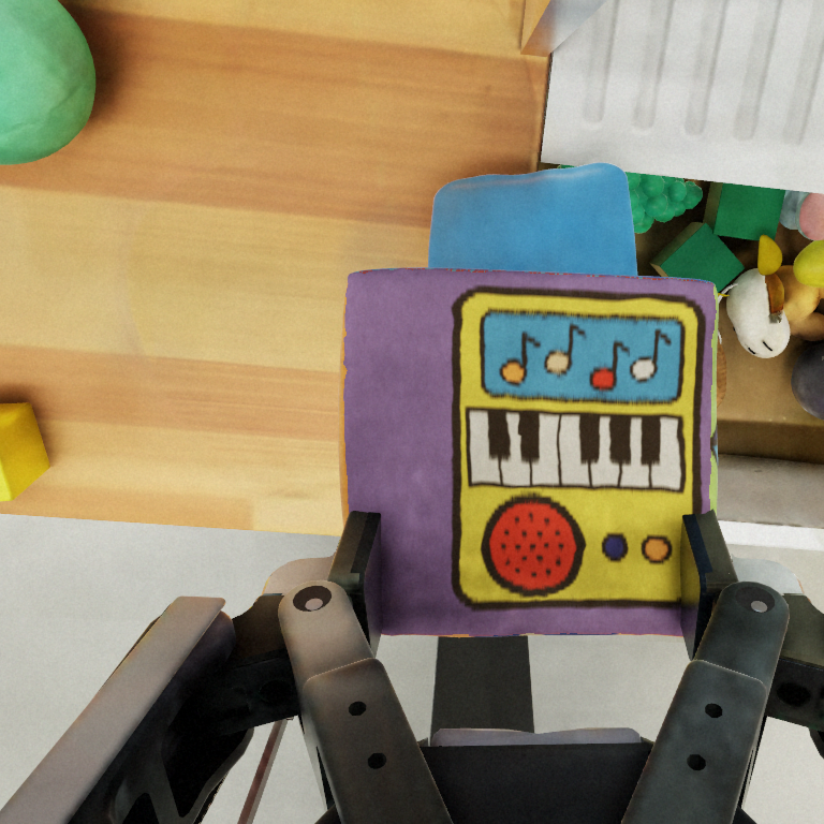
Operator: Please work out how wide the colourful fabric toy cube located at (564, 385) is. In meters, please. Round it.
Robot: 0.08 meters
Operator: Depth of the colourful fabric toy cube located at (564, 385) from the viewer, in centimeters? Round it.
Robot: 16 centimeters
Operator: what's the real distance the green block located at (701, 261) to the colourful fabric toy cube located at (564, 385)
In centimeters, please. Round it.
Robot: 24 centimeters
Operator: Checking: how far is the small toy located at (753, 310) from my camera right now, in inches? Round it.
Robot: 15 inches
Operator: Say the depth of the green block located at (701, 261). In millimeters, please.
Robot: 372 millimeters
